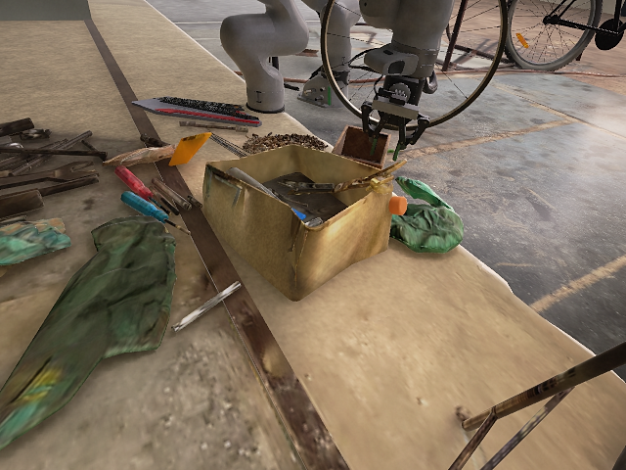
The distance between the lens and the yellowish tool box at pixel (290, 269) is 0.577 metres.
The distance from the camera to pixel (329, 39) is 1.508 metres.
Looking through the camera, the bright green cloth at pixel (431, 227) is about 0.723 metres away.
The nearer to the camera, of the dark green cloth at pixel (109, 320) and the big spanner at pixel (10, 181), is the dark green cloth.
